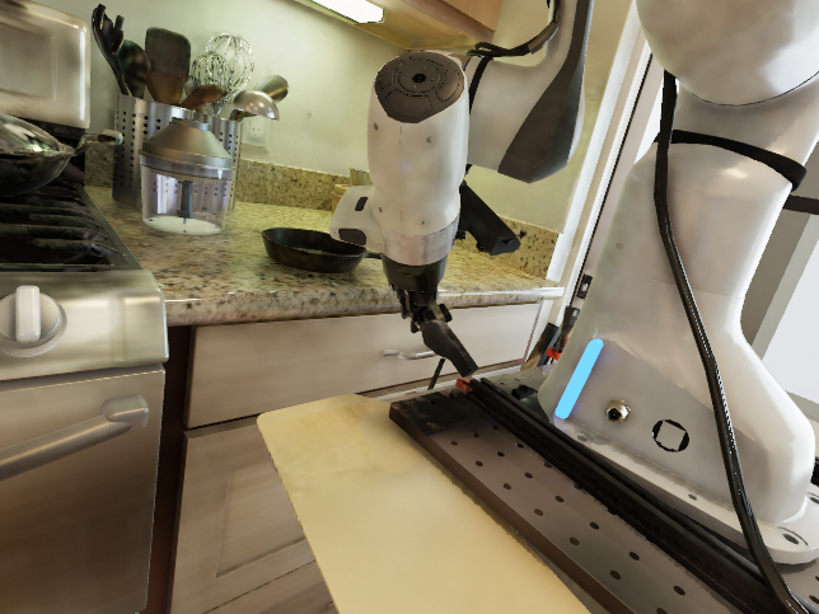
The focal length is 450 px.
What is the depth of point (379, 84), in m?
0.345
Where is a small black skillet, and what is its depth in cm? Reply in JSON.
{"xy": [296, 254], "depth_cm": 61.0}
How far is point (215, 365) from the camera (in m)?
0.515
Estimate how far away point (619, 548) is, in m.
0.270
